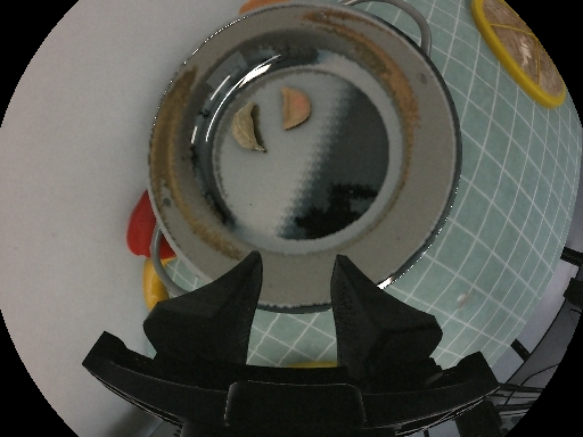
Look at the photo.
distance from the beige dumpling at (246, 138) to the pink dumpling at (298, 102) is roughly 6.2 centimetres
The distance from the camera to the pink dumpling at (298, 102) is 18.4 centimetres.
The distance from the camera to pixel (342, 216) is 20.5 centimetres.
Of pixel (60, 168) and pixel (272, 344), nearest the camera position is pixel (60, 168).
